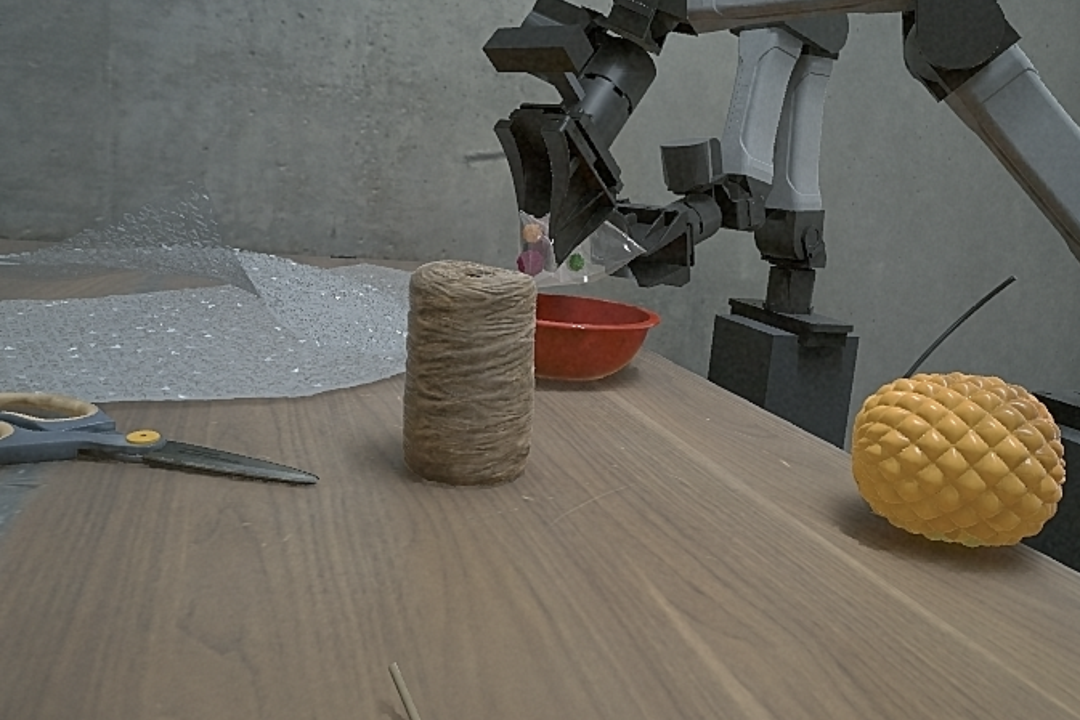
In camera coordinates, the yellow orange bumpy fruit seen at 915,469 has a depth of 37.2 centimetres.
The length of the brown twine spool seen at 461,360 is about 11.7 centimetres.
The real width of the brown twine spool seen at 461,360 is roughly 6.7 centimetres.
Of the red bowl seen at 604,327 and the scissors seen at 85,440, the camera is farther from the red bowl.
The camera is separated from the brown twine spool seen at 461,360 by 39.3 centimetres.
